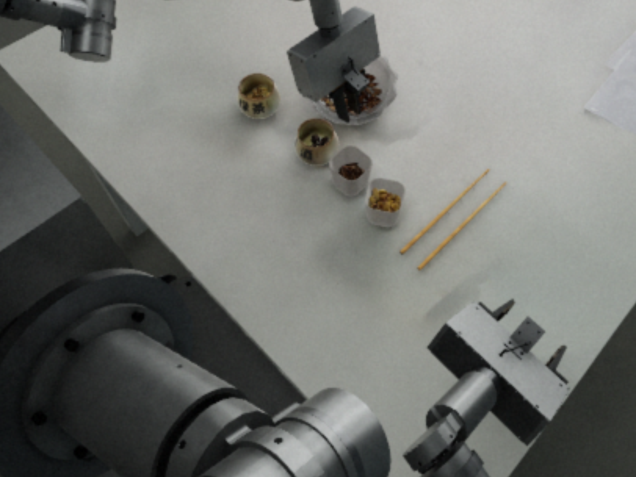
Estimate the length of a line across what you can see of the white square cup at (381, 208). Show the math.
Physical size ≈ 8.0 cm
Edges: (377, 225), (389, 179)
Size in the image = √((389 - 377)² + (225 - 179)²) = 48 px
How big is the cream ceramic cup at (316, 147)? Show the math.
Physical size ≈ 8.7 cm
Edges: (316, 118), (316, 165)
Size in the image = 165 - 118 = 47 px
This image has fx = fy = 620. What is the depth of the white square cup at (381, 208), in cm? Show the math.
Depth = focal length · physical size / size in the image = 620 · 8.0 / 48 = 103.3 cm
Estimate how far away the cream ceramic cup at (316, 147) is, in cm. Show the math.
Depth = focal length · physical size / size in the image = 620 · 8.7 / 47 = 114.8 cm
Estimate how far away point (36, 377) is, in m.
0.423
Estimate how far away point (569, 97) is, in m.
1.257
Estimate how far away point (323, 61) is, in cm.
93.9
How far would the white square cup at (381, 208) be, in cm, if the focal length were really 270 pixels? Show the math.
Depth = focal length · physical size / size in the image = 270 · 8.0 / 48 = 45.0 cm
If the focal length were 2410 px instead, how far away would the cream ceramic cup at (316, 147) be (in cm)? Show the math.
Depth = focal length · physical size / size in the image = 2410 · 8.7 / 47 = 446.1 cm
